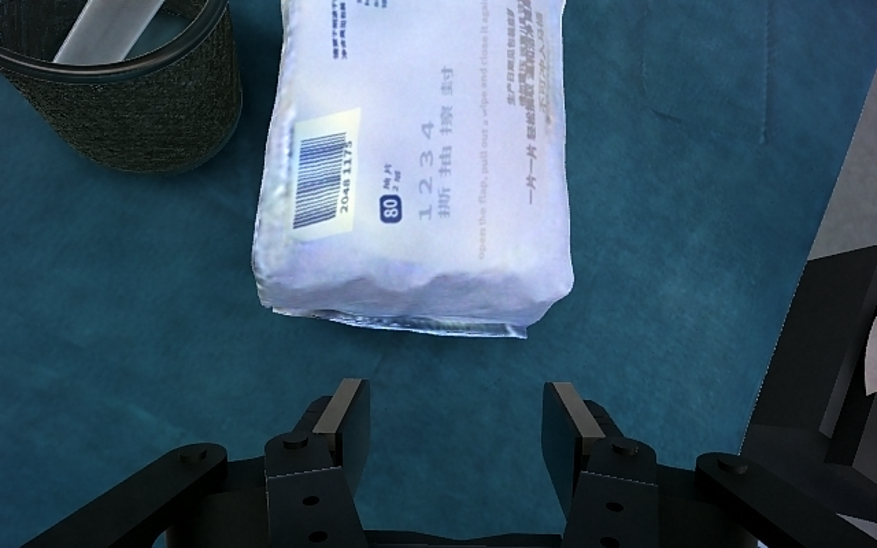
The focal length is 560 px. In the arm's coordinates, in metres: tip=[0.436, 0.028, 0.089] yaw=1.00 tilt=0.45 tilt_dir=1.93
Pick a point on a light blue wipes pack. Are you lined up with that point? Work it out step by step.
Light blue wipes pack: at (425, 173)
Spot straight below the gripper: (383, 403)
Error right in the picture ≈ -0.006 m (as if seen from straight overhead; perspective puts the point's pixel right of the landing spot)
Error up in the picture ≈ 0.077 m
Picture right, in the arm's axes = (cos(yaw), sin(yaw)) = (cos(1.00), sin(1.00)) = (0.540, 0.841)
Picture up, in the arm's axes = (-sin(yaw), cos(yaw)) = (-0.841, 0.540)
Move = error right · picture right + error up · picture up = -0.006 · (0.540, 0.841) + 0.077 · (-0.841, 0.540) = (-0.068, 0.037) m
Goal = tip + move = (0.436, 0.028) + (-0.068, 0.037) = (0.368, 0.065) m
Length of the move = √((-0.068)² + 0.037²) = 0.077 m
Lined up (within 0.02 m)? 0.077 ≥ 0.02, so no
